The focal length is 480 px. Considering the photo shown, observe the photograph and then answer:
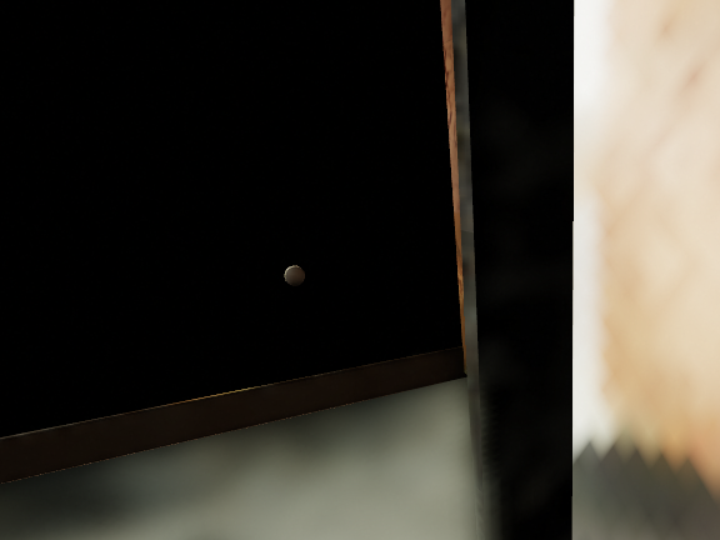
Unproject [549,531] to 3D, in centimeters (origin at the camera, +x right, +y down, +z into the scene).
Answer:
(48.0, 66.2, 118.3)

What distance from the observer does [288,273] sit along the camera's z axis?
2.884ft

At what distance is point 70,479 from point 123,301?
31.5 centimetres

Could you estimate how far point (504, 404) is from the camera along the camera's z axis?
3.553 ft

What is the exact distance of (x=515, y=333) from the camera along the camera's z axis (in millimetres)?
1064

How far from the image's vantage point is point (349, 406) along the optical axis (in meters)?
0.965

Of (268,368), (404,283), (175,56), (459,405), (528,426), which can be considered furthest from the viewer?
(528,426)

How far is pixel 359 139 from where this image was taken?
2.928 ft

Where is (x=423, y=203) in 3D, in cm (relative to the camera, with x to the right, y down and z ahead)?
(12.8, -13.4, 95.0)

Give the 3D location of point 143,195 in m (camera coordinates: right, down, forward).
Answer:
(-0.353, -0.122, 0.798)

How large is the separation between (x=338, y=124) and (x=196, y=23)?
0.905 ft

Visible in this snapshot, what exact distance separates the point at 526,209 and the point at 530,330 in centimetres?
27.8

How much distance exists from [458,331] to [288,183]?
0.472 m

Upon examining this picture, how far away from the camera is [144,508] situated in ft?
2.861

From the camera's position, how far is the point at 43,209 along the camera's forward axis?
0.760 meters

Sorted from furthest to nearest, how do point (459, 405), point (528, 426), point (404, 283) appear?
1. point (528, 426)
2. point (459, 405)
3. point (404, 283)

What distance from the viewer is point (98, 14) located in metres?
0.744

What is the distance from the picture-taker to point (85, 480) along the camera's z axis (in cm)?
83.6

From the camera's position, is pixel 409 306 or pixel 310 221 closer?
pixel 310 221

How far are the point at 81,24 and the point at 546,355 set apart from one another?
109.3 centimetres

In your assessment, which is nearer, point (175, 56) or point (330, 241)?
point (175, 56)

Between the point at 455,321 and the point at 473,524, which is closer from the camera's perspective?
the point at 455,321

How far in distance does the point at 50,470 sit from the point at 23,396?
133 millimetres
